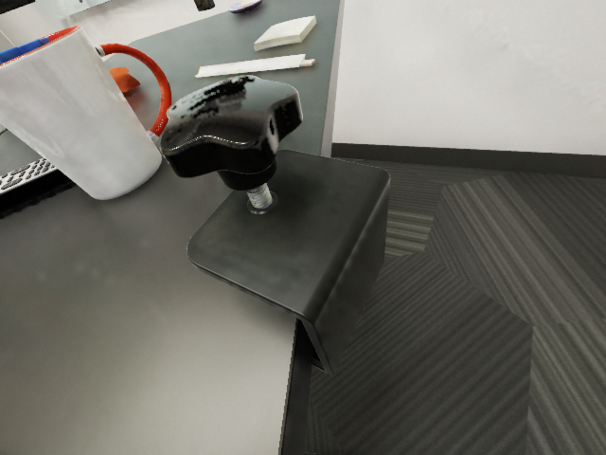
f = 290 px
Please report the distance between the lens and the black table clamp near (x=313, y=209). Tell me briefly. Depth: 12.4 cm.
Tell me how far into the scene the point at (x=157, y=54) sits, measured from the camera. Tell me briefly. 61.5 cm from the camera.
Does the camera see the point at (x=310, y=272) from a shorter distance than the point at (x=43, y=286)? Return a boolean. True
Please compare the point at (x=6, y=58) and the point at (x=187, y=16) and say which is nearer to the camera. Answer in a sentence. It's the point at (x=6, y=58).
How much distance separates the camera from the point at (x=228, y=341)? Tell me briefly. Somewhere near 14.0 cm.
